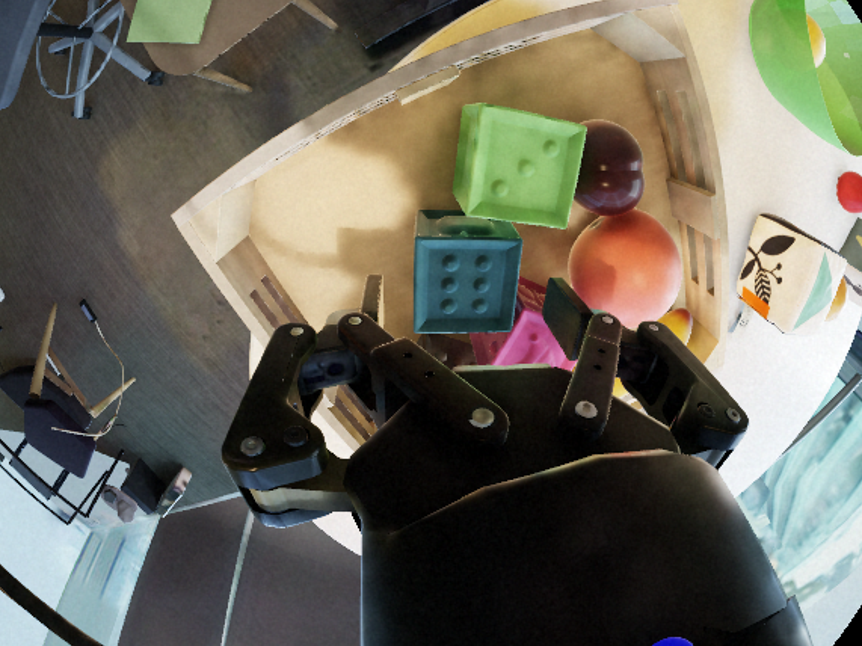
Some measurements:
sideways alignment to the green block near x=503, y=178 (centimetres; positive means left): -2
the surface at x=396, y=172 L-R distance from jaws (centimetres; positive means left): +3
nearest to gripper (the dark teal block near x=467, y=284 | the white cube near x=785, y=261): dark teal block
end effector approach distance the surface at x=361, y=429 (centimetres): 4
the surface at x=396, y=172 depth from viewpoint (centimetres): 21
lateral and vertical TCP move to the surface at x=361, y=429 (centimetres; use signs: + is left and up): [+6, -13]
forward distance from the jaw tips along the tool axis to the surface at x=421, y=187 (centimetres): 7
claw alignment to the surface at x=421, y=187 (centimetres; count left and up as positive): [+2, +4]
